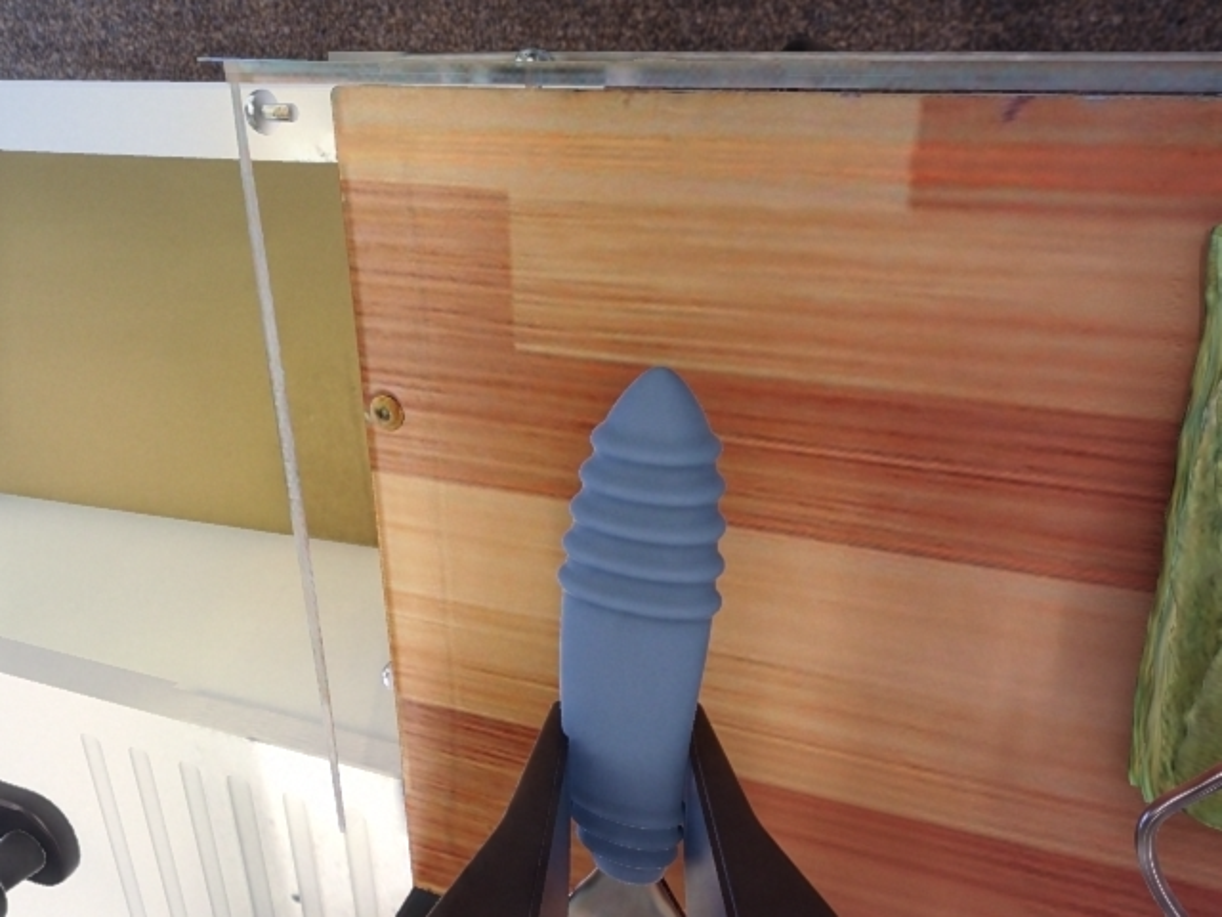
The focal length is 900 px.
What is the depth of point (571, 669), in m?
0.13
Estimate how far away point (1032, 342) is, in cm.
14.2
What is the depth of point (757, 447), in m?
0.16
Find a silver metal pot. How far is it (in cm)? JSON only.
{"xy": [1144, 853], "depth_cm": 12.6}
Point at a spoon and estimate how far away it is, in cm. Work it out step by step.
Location: (632, 833)
Edge pixels: (559, 639), (708, 646)
Span in pixels = √((708 - 559)² + (646 - 639)²) = 149 px
Actual span ≈ 2.1 cm
Distance = focal length × actual span / span in pixels = 900 × 2.1 / 149 = 12.7 cm
